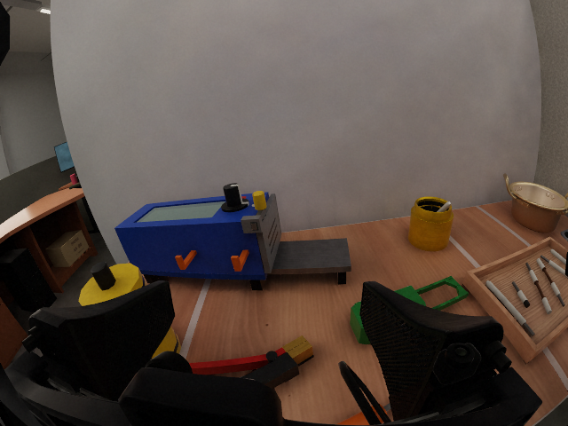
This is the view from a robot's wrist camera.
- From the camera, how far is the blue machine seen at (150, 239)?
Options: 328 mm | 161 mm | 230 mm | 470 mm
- 328 mm
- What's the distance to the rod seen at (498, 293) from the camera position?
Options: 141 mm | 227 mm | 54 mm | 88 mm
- 227 mm
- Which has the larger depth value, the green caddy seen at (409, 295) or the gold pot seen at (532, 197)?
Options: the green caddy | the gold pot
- the gold pot
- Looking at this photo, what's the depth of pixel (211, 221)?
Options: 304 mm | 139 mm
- 304 mm
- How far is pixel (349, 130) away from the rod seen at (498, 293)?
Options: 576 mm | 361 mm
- 361 mm
